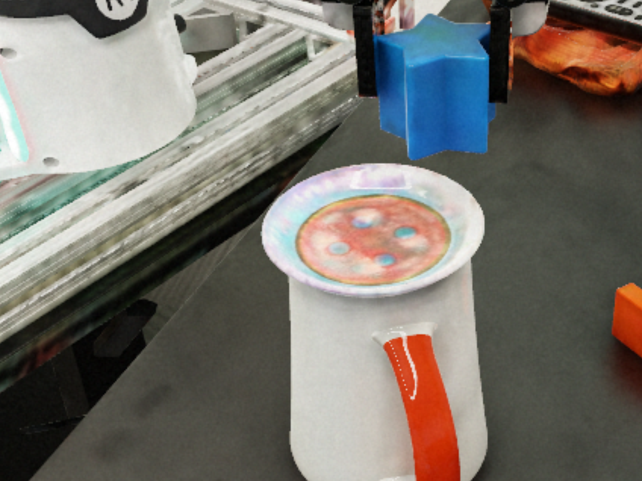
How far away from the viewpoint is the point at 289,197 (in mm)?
441

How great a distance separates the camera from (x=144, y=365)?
546mm

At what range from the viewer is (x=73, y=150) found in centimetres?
66.3

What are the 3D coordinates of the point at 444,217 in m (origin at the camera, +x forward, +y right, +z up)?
(0.431, 0.050, 0.010)

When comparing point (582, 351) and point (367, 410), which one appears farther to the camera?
point (582, 351)

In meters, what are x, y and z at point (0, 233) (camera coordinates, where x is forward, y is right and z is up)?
(0.704, -0.218, 0.004)

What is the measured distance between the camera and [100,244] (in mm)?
661

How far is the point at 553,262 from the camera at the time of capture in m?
0.592

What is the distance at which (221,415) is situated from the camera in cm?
51.3

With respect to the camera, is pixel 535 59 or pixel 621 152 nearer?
pixel 621 152

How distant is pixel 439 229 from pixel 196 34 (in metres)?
0.543

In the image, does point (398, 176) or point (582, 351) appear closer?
point (398, 176)

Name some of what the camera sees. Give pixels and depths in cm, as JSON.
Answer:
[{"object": "blue toy block", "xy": [415, 73], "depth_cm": 36.6}, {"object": "small dish", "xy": [321, 245], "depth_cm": 42.4}]

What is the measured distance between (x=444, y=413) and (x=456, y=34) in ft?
0.456

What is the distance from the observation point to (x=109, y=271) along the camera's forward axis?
2.217 ft

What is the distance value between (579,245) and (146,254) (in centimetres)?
27.5

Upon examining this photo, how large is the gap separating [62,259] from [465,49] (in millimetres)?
352

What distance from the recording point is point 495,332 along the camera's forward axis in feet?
1.800
